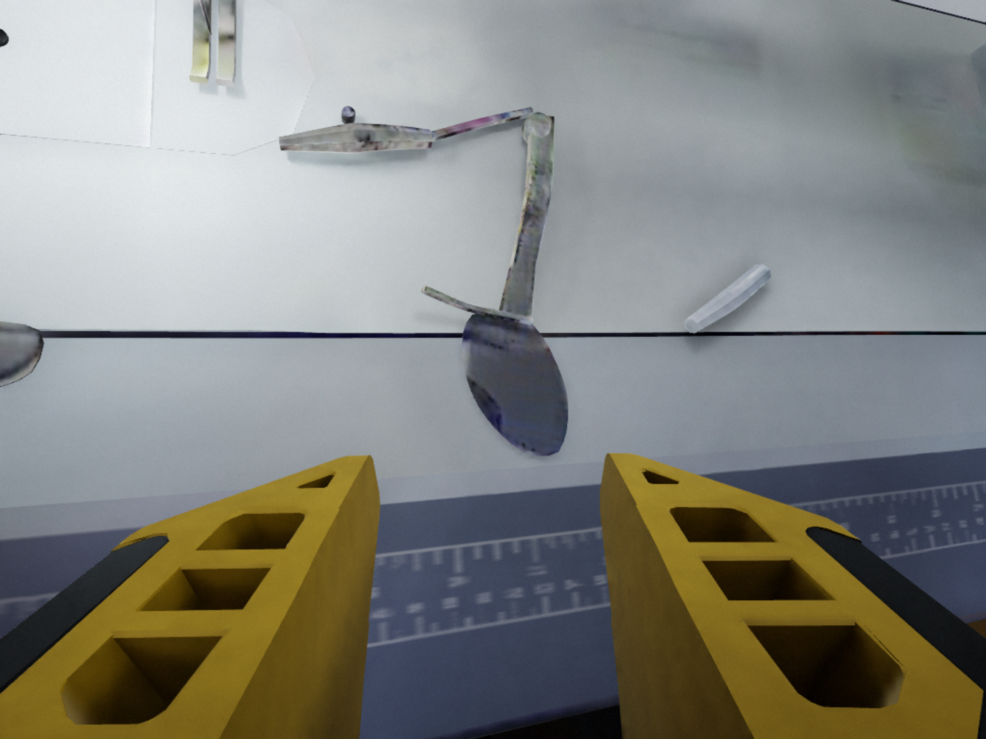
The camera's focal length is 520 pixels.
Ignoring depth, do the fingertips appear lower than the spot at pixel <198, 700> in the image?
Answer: No.
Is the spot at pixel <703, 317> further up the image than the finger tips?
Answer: Yes.
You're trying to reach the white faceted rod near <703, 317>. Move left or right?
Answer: Right.
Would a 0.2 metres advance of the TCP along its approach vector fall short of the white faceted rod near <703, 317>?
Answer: No.
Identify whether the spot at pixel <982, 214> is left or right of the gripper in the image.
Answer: Right.
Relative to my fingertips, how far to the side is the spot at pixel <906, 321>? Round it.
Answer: Right 0.18 metres.
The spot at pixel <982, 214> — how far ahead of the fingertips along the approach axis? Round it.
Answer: 0.19 metres.
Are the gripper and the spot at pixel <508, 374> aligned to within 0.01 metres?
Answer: No.
